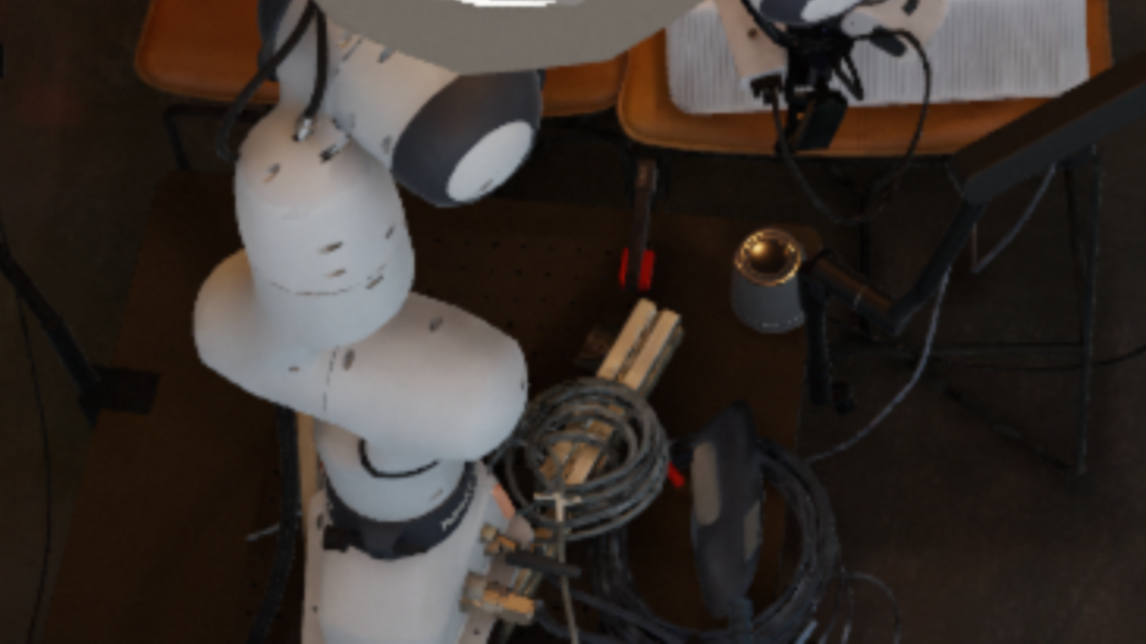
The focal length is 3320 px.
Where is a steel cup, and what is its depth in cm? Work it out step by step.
Pixel: (780, 309)
Edge pixels: (764, 332), (770, 226)
Size in pixels = √((770 − 764)² + (332 − 226)²) = 106 px
True size ≈ 9.6 cm
Distance = focal length × true size / size in pixels = 3320 × 9.6 / 106 = 300.7 cm
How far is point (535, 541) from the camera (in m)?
2.729
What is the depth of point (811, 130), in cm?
265.6
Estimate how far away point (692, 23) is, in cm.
287.2
